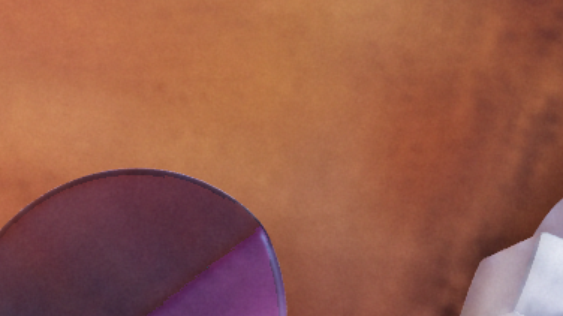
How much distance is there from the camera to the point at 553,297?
139 millimetres

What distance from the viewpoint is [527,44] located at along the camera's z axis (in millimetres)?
177

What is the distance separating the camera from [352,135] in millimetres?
173

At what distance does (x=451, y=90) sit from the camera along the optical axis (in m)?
0.17

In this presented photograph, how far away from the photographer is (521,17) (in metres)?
0.18

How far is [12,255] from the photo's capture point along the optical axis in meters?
0.10

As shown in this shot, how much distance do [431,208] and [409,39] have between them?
0.03 meters

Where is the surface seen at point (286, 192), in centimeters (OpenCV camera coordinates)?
(0.1, 0.5, 17.0)

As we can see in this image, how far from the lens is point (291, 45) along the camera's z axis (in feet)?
0.57

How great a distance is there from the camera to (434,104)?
174 mm

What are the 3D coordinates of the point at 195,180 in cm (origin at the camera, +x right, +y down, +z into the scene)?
(-0.7, 0.2, 9.6)

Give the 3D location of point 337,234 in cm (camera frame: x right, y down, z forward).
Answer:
(0.8, 1.1, 17.0)

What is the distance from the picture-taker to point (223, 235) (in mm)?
91

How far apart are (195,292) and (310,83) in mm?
87
